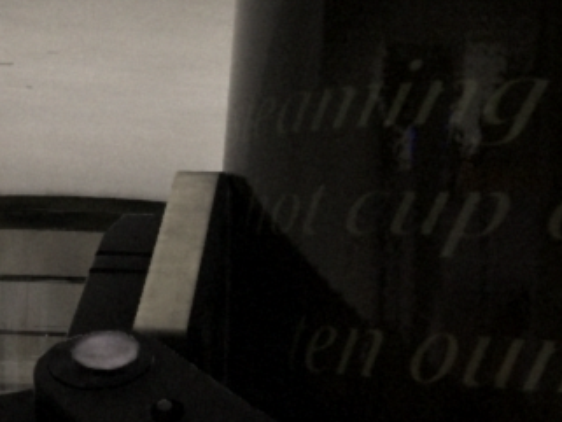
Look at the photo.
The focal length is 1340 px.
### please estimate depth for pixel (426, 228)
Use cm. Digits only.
12.0

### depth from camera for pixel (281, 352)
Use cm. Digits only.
13.2

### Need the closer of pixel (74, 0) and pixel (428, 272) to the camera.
pixel (428, 272)

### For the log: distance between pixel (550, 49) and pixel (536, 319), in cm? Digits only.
2.4

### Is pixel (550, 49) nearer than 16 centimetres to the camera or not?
yes

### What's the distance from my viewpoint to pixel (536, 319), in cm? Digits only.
11.6

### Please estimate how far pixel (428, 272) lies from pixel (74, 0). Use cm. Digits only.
18.2

